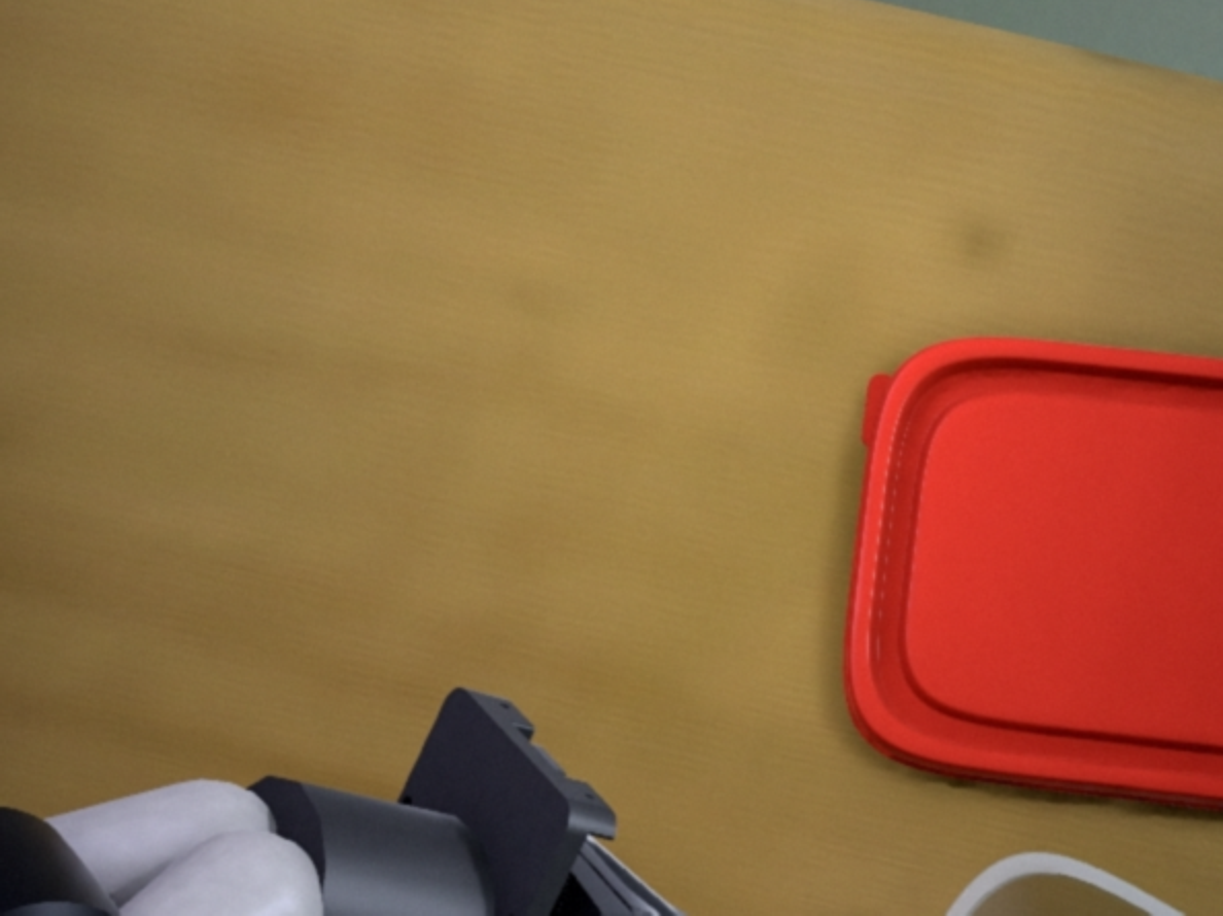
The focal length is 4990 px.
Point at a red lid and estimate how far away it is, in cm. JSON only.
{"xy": [1166, 647], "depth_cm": 130.8}
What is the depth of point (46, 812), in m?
1.32
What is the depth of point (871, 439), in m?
1.33
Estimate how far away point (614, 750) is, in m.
1.32
